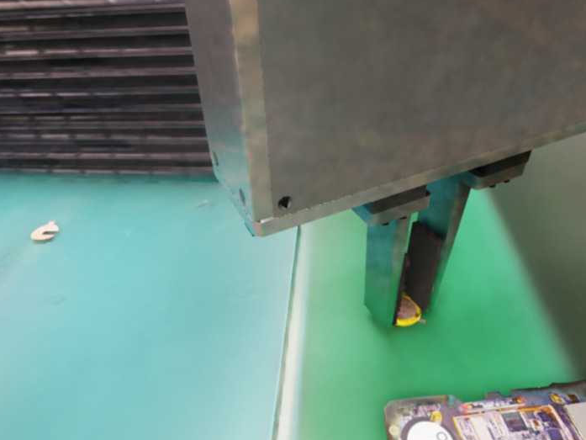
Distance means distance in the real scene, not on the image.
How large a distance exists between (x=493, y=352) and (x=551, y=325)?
0.131 feet

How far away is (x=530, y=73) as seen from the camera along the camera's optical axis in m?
0.139

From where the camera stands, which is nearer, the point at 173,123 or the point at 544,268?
the point at 544,268

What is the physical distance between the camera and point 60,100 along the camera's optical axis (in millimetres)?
309

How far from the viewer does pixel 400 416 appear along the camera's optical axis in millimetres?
181

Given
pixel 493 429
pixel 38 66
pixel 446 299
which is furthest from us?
pixel 38 66

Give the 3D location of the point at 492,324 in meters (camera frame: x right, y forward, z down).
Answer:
(0.106, 0.225, 0.056)

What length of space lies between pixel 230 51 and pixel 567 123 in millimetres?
139

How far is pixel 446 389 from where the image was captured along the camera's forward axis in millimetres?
196

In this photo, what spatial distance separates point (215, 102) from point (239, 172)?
22 mm

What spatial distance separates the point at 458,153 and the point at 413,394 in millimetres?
115

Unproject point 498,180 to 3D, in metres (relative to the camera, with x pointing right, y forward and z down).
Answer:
(0.083, 0.170, -0.016)

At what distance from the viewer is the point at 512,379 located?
199 millimetres

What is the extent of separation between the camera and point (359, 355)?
21.3 centimetres

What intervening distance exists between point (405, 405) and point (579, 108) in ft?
0.461

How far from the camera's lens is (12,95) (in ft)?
1.006

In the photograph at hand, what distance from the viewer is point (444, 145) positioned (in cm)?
13.9

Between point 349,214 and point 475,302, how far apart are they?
0.346 feet

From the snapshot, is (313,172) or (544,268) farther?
(544,268)

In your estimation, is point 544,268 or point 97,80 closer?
point 544,268

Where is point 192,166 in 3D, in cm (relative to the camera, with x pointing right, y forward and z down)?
(-7.8, 32.8, -4.2)

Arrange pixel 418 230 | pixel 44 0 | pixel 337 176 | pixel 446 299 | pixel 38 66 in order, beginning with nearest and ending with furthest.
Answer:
1. pixel 337 176
2. pixel 418 230
3. pixel 446 299
4. pixel 44 0
5. pixel 38 66

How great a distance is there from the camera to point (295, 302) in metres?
0.242
